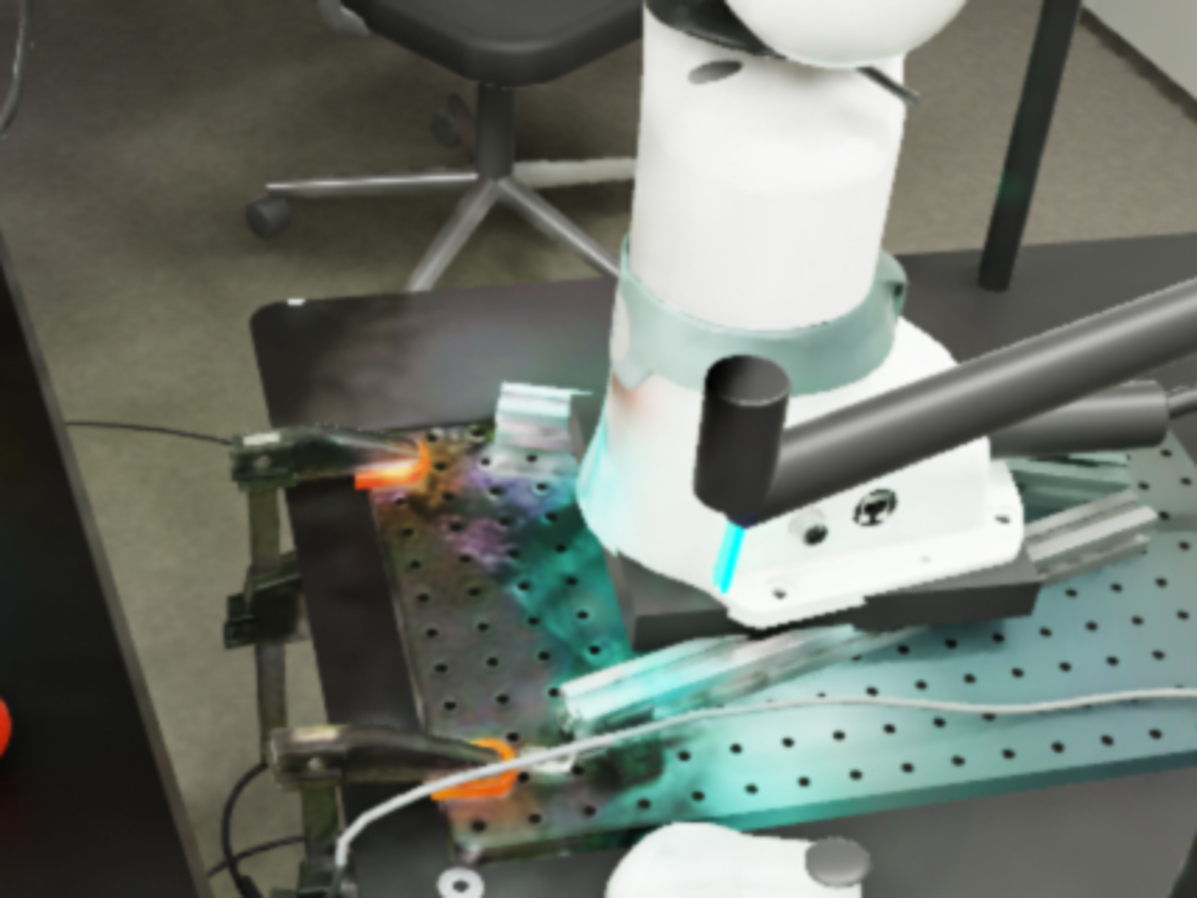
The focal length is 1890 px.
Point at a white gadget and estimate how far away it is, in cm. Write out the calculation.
Pixel: (823, 874)
Opposite edges: (610, 878), (863, 878)
Size in the image = 863 - 610 = 253 px
Physical size ≈ 10.9 cm
Depth = focal length × physical size / size in the image = 1890 × 10.9 / 253 = 81.4 cm
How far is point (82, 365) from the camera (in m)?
2.393
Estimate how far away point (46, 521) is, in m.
1.098
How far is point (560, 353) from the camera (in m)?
1.124
